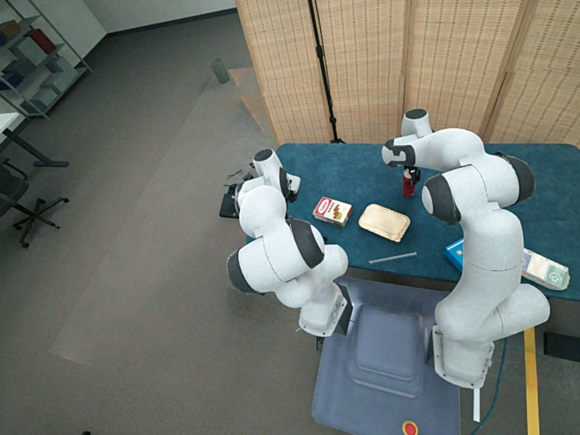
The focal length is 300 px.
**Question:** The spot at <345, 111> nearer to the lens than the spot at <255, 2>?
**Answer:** No

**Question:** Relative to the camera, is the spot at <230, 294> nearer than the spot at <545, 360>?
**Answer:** No

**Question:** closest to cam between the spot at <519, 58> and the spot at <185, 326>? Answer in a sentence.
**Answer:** Measured from the camera, the closer of the spot at <519, 58> and the spot at <185, 326> is the spot at <519, 58>.

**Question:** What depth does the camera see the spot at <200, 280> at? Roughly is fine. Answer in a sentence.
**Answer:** The depth of the spot at <200, 280> is 8 feet.

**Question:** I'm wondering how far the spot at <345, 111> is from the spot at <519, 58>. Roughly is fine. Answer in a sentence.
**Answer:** Between the spot at <519, 58> and the spot at <345, 111>, the distance is 3 feet.

